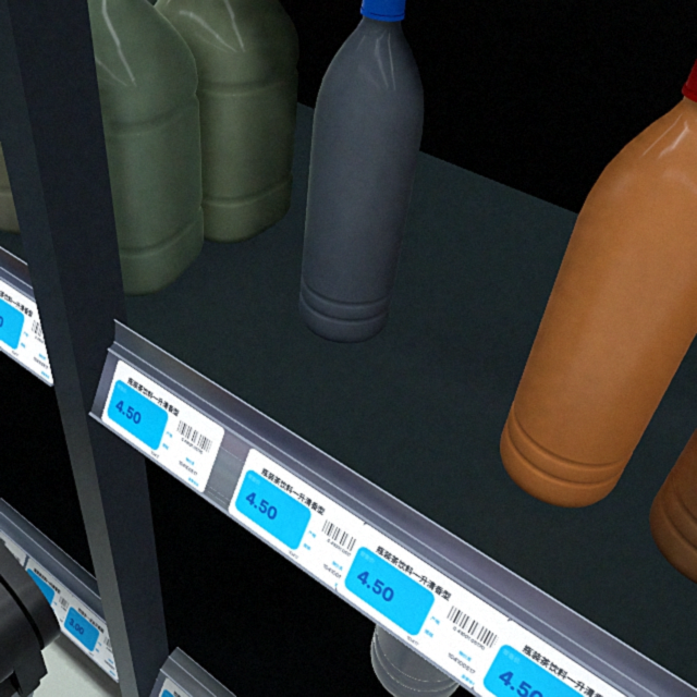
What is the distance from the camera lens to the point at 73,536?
74.0cm

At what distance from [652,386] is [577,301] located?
5.1 cm

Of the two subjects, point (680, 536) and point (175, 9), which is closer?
point (680, 536)

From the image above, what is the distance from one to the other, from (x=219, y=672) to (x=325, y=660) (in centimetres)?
9.6

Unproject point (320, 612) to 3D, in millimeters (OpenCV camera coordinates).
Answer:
(-27, 257, 705)

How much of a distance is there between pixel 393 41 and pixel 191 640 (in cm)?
55.5

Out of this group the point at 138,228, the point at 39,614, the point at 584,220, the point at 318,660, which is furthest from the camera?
the point at 318,660

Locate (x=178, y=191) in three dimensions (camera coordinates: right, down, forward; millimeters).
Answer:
(-101, -93, 427)

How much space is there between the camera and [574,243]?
294 millimetres

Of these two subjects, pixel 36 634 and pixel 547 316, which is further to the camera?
pixel 36 634

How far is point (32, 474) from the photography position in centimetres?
79.4

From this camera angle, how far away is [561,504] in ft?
1.16

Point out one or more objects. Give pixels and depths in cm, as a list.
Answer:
- dark grey bottle [337, 294]: 41.3 cm
- orange bottle [631, 223]: 26.6 cm

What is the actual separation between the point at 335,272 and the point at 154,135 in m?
0.12

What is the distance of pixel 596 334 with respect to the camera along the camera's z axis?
0.29 m

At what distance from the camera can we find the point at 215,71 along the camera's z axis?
42.7 cm

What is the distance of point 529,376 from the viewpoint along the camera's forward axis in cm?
33.7

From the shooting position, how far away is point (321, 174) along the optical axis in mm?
375
